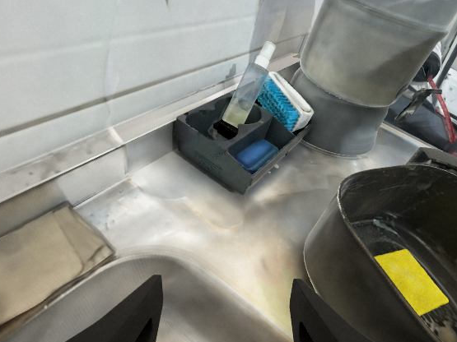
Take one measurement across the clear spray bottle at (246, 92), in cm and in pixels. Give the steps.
Real size ≈ 10.9 cm
Endpoints: (230, 124), (260, 65)
Size in the image = √((260 - 230)² + (124 - 65)²) = 66 px
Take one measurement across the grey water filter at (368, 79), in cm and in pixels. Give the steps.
Real size ≈ 24.2 cm
Endpoints: (341, 154), (392, 16)
Size in the image = √((392 - 341)² + (154 - 16)²) = 147 px
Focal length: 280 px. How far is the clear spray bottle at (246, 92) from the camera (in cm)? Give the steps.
Depth = focal length · real size / size in the image = 280 · 10.9 / 66 = 46.2 cm
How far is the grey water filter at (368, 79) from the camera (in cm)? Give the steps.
Depth = focal length · real size / size in the image = 280 · 24.2 / 147 = 46.1 cm
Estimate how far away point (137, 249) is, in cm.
32.9
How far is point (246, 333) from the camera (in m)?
0.34
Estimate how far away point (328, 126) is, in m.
0.54
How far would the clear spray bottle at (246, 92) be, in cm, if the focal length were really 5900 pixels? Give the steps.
Depth = focal length · real size / size in the image = 5900 · 10.9 / 66 = 974.4 cm
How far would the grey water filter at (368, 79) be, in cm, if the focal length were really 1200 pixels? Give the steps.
Depth = focal length · real size / size in the image = 1200 · 24.2 / 147 = 197.6 cm
